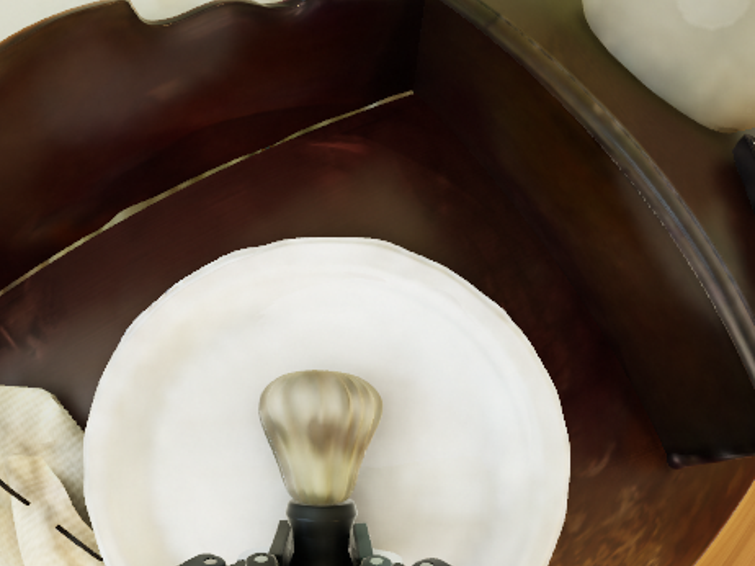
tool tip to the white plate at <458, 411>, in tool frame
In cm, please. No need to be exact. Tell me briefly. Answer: Should be 7 centimetres right, 6 centimetres up and 2 centimetres forward.
